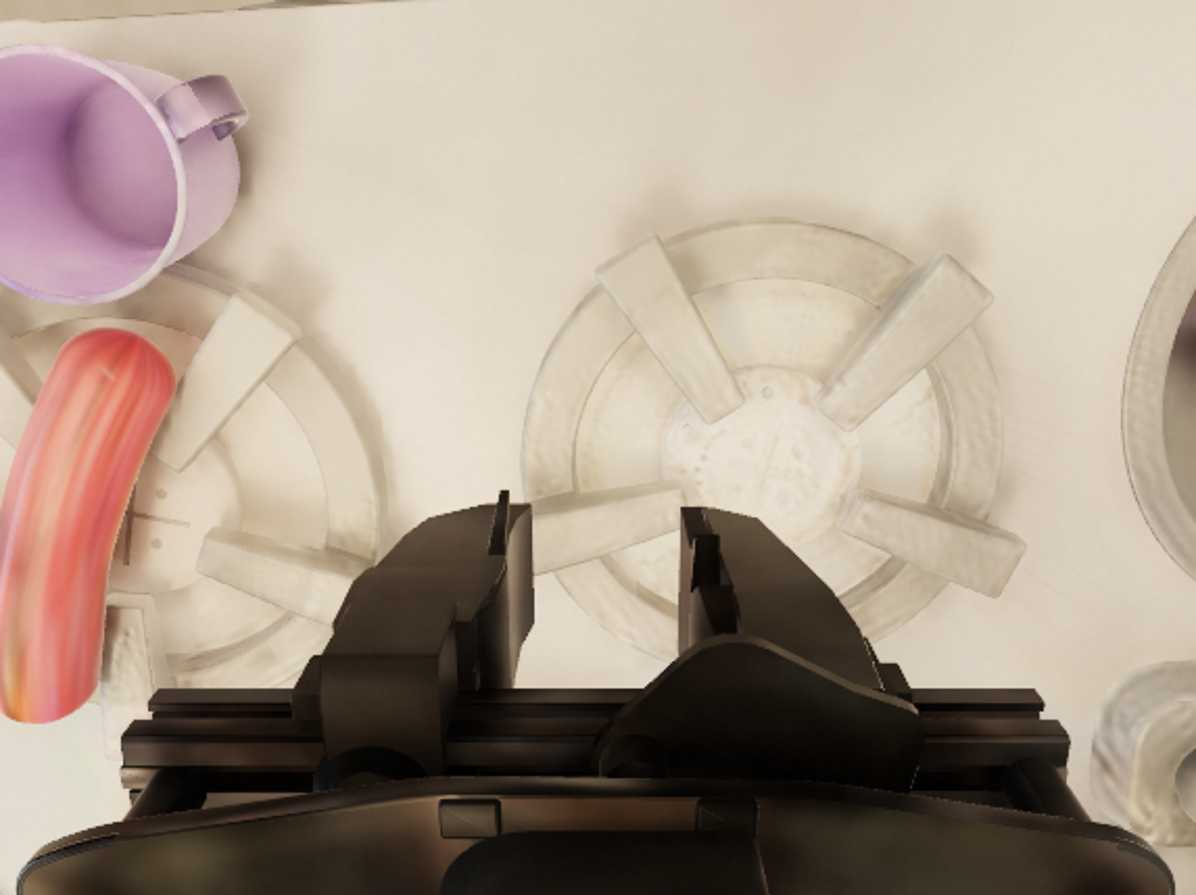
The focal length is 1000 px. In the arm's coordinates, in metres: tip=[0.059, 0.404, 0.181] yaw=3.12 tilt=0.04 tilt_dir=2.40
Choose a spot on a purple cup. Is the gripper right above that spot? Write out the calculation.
Purple cup: pixel (97, 167)
Where the gripper would land: (592, 370)
Offset right in the picture: about -0.121 m
Offset up in the picture: about 0.050 m
Picture right, in the arm's axes = (cos(yaw), sin(yaw)) = (cos(3.12), sin(3.12)) = (-1.000, 0.022)
Picture up, in the arm's axes = (-sin(yaw), cos(yaw)) = (-0.022, -1.000)
Move = offset right * picture right + offset up * picture up = -0.121 * (-1.000, 0.022) + 0.050 * (-0.022, -1.000) = (0.120, -0.053) m
Target = tip + move = (0.059, 0.404) + (0.120, -0.053) = (0.179, 0.351) m
Distance to move = sqrt(0.120^2 + (-0.053)^2) = 0.131 m
Lined up (within 0.02 m)? 0.131 >= 0.02, so no
